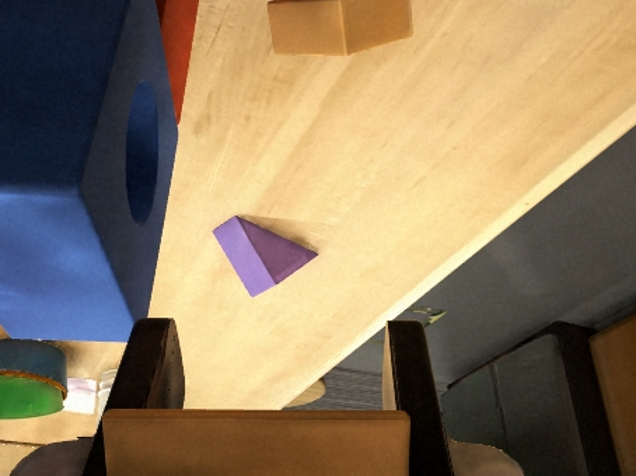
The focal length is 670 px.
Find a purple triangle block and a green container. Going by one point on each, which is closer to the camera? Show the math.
Purple triangle block: pixel (275, 262), depth ≈ 62.8 cm
Green container: pixel (13, 398), depth ≈ 80.1 cm
Comparison: 62.8 < 80.1
Closer: purple triangle block
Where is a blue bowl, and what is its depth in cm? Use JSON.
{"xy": [37, 357], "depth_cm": 83.8}
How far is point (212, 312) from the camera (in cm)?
79.4
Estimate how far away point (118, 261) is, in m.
0.155
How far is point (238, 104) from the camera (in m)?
0.495
